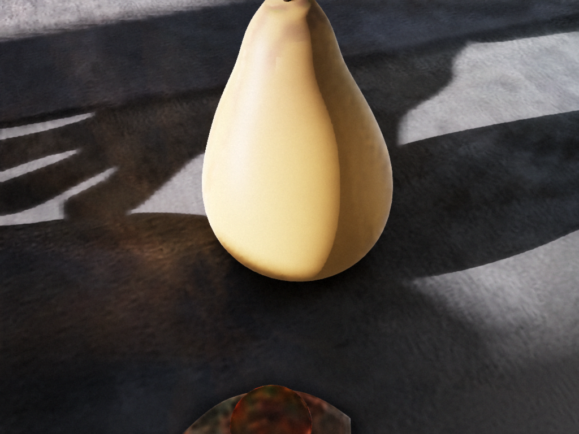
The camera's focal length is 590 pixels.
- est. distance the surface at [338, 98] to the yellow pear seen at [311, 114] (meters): 0.012
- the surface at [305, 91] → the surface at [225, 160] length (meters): 0.038
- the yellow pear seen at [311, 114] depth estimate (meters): 0.201
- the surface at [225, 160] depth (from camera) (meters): 0.211
